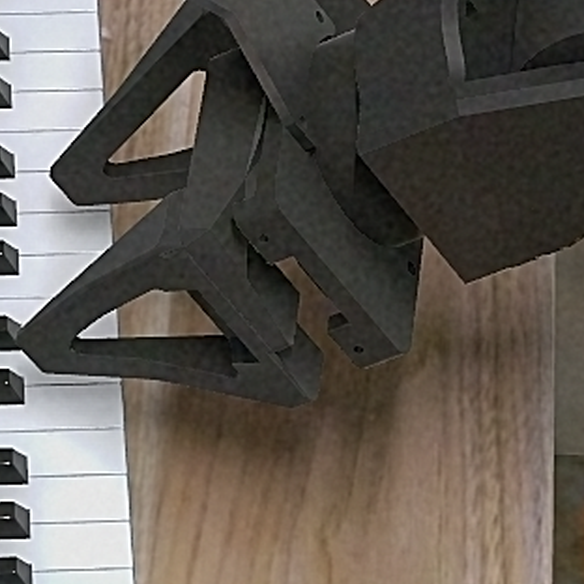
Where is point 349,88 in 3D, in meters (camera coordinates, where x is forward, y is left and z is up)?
(1.138, -0.015, 0.052)

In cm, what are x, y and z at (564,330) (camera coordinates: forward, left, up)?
(235.4, -14.3, -2.0)

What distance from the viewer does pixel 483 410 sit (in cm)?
123.8

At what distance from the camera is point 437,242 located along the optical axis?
1.136 meters

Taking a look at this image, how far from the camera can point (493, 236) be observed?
3.715 feet

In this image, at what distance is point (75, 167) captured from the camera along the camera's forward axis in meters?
1.226

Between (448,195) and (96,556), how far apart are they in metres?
0.136

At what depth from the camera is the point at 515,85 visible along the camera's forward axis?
1101mm

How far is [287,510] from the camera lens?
1212mm

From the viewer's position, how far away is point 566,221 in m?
1.126

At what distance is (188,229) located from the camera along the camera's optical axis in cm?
112.4

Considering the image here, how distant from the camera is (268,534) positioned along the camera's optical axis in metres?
1.206

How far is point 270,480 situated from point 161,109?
6.04 inches

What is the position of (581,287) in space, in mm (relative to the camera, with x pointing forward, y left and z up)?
(2331, -151, 2)
